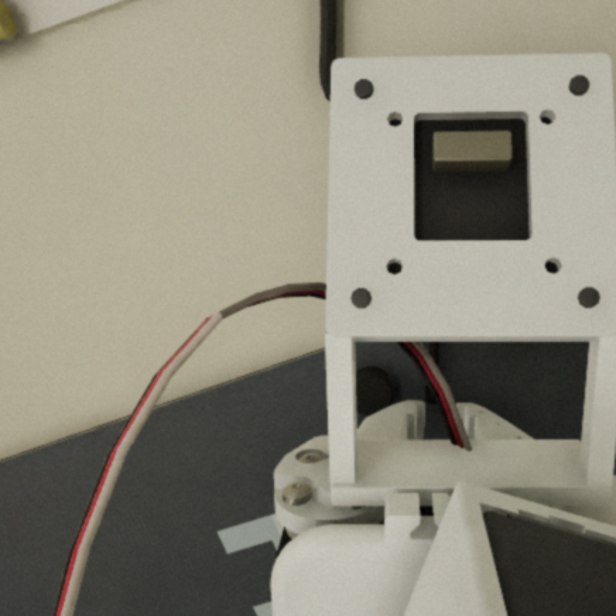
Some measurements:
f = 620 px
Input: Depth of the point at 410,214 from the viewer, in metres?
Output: 0.095 metres
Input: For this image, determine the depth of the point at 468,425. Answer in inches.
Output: 6.6 inches
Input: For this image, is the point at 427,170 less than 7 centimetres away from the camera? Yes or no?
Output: no
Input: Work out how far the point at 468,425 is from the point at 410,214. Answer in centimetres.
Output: 9.1 centimetres
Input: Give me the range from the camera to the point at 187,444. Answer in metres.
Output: 0.213 metres
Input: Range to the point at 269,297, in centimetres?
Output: 10.1 centimetres
